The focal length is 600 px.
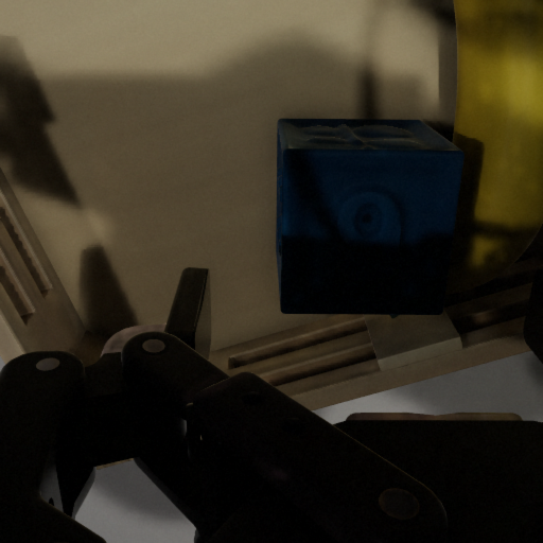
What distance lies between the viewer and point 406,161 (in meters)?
0.18

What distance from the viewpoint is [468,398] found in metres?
0.28

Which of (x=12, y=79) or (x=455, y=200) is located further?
(x=12, y=79)

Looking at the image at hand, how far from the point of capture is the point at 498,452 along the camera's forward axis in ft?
0.31

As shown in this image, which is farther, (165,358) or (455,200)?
(455,200)

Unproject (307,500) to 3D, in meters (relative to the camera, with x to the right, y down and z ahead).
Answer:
(0.005, 0.030, 0.079)

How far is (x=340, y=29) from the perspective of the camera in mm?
211

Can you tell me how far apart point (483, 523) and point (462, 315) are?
15.6 centimetres

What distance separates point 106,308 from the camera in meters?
0.26

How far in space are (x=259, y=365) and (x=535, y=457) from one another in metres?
0.16

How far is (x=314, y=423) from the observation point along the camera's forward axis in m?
0.09

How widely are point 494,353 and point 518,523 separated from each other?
13.9 cm

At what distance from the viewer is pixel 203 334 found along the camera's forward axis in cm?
14.0

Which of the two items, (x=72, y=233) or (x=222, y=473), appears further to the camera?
(x=72, y=233)

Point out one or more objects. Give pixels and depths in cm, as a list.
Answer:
- blue block (347, 208): 18.3 cm

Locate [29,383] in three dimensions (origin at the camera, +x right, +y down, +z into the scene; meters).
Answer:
(-0.041, 0.019, 0.103)

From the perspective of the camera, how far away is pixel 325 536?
0.08 metres

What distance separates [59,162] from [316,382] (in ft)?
0.42
